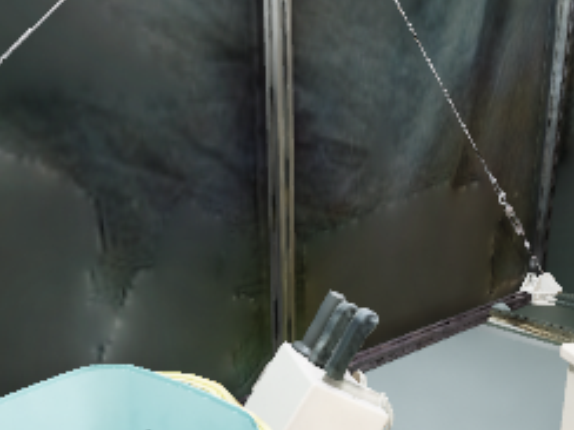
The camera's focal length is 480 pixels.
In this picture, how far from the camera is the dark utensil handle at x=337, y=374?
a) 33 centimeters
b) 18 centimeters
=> a
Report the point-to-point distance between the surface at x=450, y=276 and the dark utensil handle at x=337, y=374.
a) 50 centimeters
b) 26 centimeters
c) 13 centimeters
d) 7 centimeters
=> a
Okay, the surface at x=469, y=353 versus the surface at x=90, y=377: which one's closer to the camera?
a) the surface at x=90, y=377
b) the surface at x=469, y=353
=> a
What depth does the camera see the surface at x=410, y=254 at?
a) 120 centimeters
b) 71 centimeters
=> b
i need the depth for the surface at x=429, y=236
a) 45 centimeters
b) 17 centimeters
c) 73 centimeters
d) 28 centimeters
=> c
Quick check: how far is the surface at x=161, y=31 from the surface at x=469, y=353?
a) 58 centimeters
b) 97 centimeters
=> a
